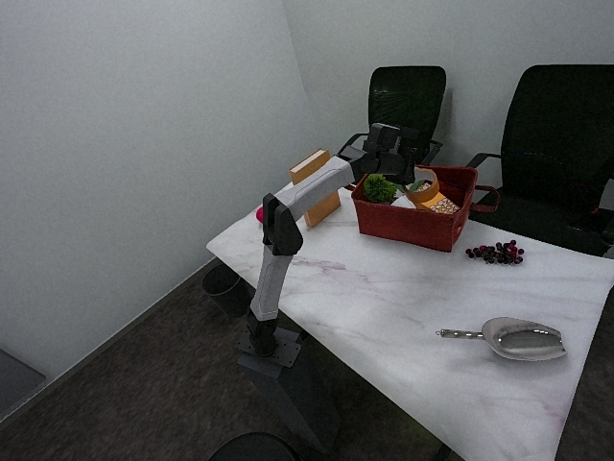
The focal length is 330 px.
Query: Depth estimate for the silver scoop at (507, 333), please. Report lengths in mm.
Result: Roughly 797 mm from the viewpoint.
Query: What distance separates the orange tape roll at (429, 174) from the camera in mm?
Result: Maybe 921 mm.
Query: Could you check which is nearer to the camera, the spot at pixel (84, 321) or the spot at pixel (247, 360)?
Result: The spot at pixel (247, 360) is nearer the lens.
